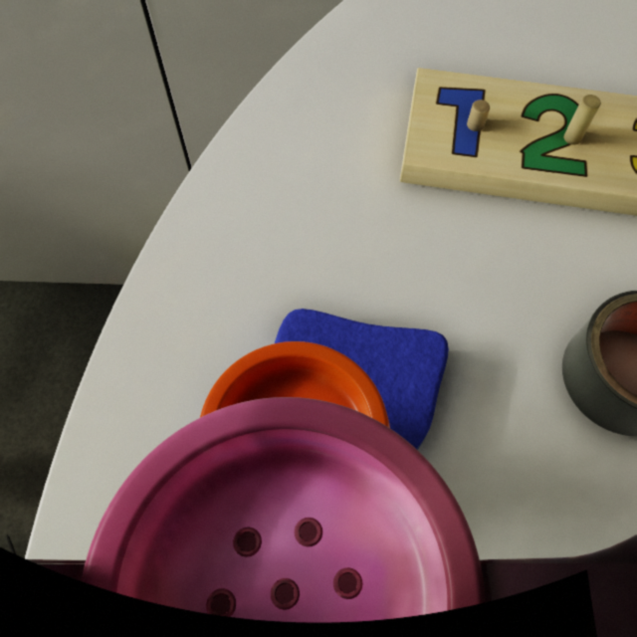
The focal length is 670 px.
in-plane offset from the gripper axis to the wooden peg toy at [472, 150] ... 2.7 in to the right, 2.0 in up.
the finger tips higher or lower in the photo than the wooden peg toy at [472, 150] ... Lower.
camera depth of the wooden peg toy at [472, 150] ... 10.9 in.
